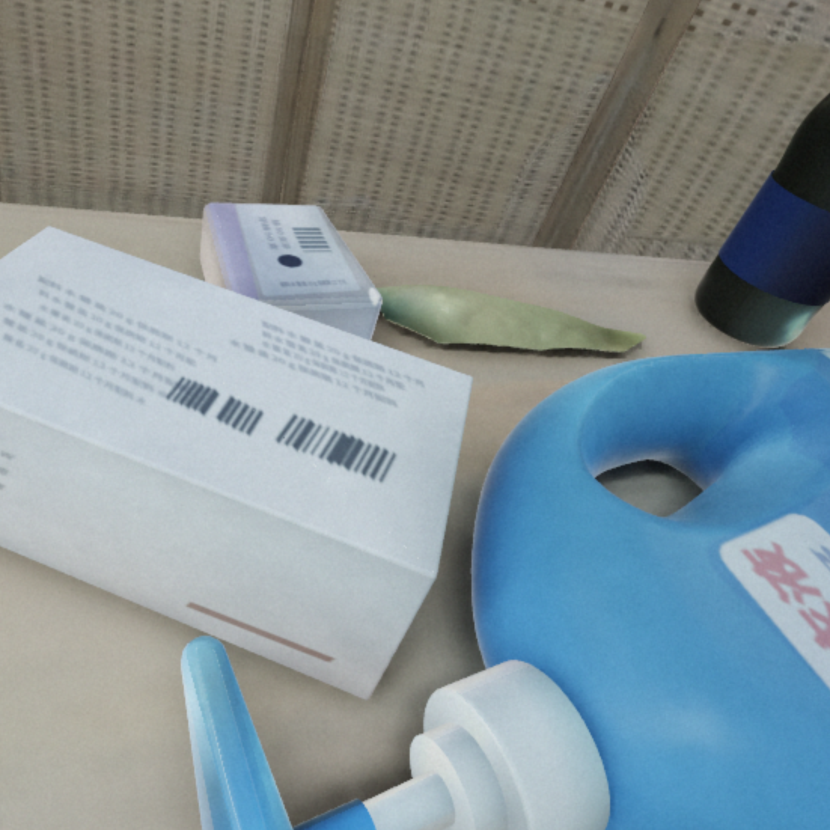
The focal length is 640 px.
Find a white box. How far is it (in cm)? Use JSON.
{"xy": [320, 491], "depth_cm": 12.9}
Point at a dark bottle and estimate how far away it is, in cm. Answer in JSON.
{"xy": [788, 241], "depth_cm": 29.3}
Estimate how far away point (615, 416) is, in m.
0.184
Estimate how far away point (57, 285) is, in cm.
16.1
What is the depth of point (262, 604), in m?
0.144
